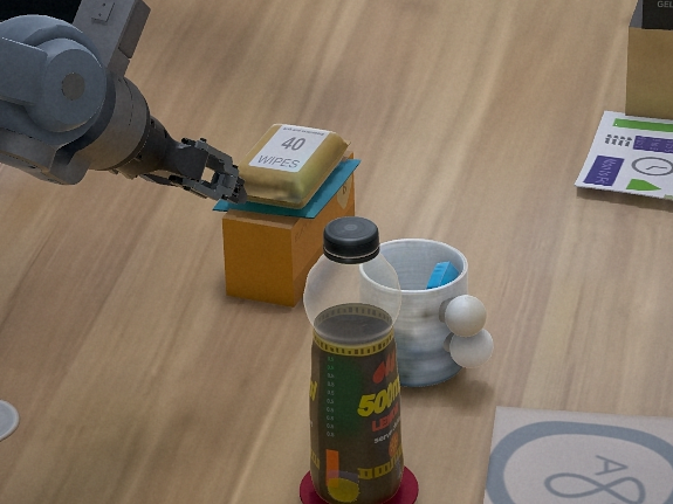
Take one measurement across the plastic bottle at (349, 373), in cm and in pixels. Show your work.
Physical size ≈ 6.5 cm
Endpoints: (311, 374), (397, 373)
Apparent size = sqrt((397 - 311)^2 + (374 - 373)^2) = 86 px
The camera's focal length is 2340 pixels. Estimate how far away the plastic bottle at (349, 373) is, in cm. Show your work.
Distance = focal length * physical size / apparent size = 2340 * 6.5 / 86 = 176.9 cm
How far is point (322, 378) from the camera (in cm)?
173.4
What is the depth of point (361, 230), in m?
1.692
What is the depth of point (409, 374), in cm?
192.5
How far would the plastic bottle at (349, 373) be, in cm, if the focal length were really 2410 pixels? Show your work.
Distance = focal length * physical size / apparent size = 2410 * 6.5 / 86 = 182.2 cm
